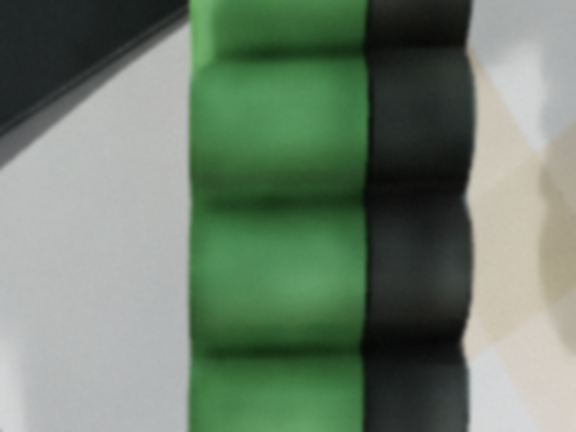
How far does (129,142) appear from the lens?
0.896ft

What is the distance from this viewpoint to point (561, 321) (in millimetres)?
198

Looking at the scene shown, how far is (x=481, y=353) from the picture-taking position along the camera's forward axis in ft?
0.682

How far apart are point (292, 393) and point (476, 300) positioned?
13.9 cm

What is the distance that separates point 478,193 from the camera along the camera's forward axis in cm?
21.1

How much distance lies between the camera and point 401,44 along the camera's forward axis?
0.080 meters

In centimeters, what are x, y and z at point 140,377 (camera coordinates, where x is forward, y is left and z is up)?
(26.3, 3.5, -3.8)

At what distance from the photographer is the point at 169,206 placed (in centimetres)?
26.3

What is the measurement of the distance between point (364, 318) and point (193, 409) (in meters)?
0.013

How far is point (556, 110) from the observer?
0.667ft

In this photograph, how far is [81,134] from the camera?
285 millimetres

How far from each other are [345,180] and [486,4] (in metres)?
0.146

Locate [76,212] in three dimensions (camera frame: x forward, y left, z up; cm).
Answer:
(28.3, 5.3, 0.1)

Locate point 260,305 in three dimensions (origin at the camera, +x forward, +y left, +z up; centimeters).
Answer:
(7.5, 0.2, -0.6)

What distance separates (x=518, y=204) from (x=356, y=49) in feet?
0.432

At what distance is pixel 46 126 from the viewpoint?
139 mm
